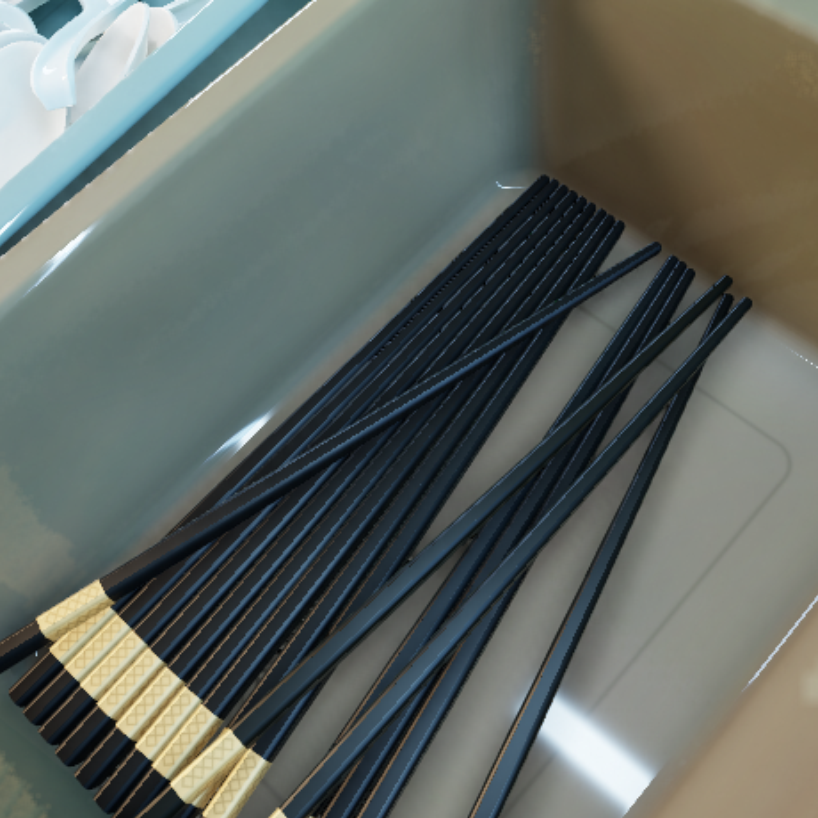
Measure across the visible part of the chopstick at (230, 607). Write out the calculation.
Actual span ≈ 12.7 cm
Edge pixels: (82, 785), (376, 435)
Span in pixels = √((376 - 82)² + (785 - 435)²) = 457 px
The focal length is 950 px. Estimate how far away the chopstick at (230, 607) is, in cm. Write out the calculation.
Distance = focal length × actual span / span in pixels = 950 × 12.7 / 457 = 26.4 cm
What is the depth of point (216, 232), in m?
0.261
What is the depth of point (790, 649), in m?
0.252
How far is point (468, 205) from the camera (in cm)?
32.8
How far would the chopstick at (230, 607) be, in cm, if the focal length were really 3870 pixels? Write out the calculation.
Distance = focal length × actual span / span in pixels = 3870 × 12.7 / 457 = 107.5 cm
